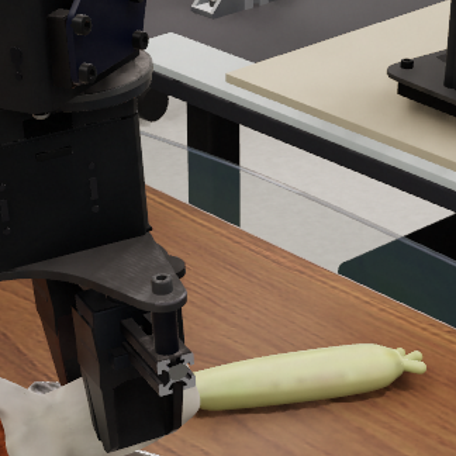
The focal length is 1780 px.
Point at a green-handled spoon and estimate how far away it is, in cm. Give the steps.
Location: (234, 384)
Edge pixels: (307, 350), (314, 401)
Apparent size = sqrt((314 - 307)^2 + (401 - 350)^2) = 51 px
True size: about 2.0 cm
Distance = focal length * true size / apparent size = 1780 * 2.0 / 51 = 69.8 cm
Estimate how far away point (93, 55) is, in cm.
42.3
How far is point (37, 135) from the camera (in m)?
0.445
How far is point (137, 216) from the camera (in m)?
0.469
